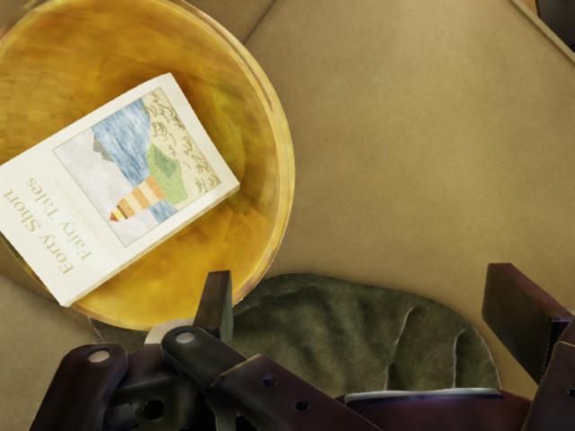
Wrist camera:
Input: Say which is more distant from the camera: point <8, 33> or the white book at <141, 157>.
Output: The white book at <141, 157>.
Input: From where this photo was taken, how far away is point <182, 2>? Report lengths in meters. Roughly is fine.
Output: Approximately 0.33 m.
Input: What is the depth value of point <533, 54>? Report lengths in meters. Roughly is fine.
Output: Approximately 0.47 m.
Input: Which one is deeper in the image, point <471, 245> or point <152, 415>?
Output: Point <471, 245>.
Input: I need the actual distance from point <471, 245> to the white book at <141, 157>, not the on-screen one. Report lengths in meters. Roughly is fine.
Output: Approximately 0.36 m.
